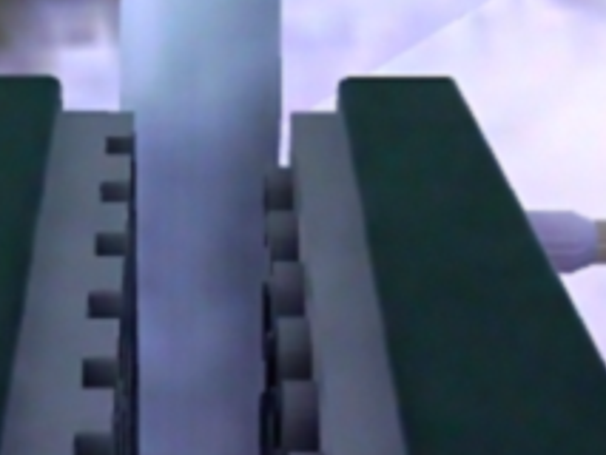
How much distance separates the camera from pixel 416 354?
0.055 m

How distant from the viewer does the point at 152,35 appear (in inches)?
3.00

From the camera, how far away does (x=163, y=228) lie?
77 mm

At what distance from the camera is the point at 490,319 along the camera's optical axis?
0.057 m

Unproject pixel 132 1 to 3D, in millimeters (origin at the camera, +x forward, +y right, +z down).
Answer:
(77, -7, -9)

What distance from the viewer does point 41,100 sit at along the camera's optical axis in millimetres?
72

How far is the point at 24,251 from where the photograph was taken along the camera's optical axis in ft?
0.199

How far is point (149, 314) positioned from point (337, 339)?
22 millimetres

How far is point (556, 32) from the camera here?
0.110 m

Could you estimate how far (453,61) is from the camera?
110 millimetres

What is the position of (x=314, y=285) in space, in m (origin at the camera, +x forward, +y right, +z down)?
(0.061, 0.000, 0.002)

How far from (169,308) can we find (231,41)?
0.011 meters

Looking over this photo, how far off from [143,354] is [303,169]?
0.014 metres

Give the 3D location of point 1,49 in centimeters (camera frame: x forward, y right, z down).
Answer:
(10.9, -1.8, -1.0)

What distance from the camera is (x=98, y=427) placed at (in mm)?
53
